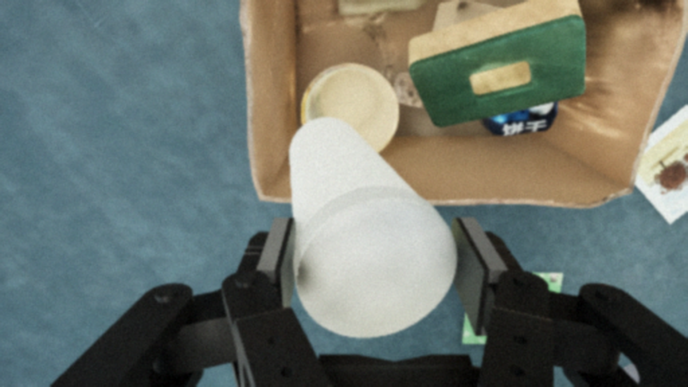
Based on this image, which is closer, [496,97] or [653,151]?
[496,97]

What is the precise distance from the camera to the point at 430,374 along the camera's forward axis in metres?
0.088

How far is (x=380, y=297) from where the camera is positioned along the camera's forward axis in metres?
0.151

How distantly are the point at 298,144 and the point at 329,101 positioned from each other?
0.645ft

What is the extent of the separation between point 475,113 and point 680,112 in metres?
0.220

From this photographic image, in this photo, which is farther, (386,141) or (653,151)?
(653,151)

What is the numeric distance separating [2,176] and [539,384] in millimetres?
518

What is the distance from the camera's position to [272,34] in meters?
0.300

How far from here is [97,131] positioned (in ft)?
1.401

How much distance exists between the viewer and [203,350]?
0.112m

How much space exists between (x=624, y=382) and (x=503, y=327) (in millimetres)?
45

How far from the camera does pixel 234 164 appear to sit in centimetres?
43.8

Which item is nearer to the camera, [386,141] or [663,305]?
[386,141]

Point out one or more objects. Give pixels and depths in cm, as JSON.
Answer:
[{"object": "white container", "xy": [350, 165], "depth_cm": 16.7}, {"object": "green rectangular block", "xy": [457, 58], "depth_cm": 30.1}]

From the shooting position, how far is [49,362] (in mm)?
522

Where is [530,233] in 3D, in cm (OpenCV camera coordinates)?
(18.8, 4.0, 46.3)

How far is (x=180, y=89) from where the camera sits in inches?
16.27

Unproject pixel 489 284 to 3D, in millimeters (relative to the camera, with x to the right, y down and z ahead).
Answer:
(40, 25, 124)
